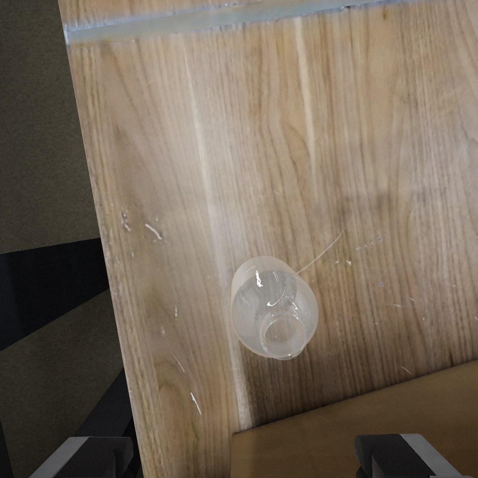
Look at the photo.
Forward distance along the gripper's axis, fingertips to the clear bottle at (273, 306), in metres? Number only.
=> 0.12
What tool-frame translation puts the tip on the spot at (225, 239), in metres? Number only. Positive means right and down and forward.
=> [-0.02, -0.07, +0.23]
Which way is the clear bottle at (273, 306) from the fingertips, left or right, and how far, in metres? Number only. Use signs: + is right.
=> +0.02
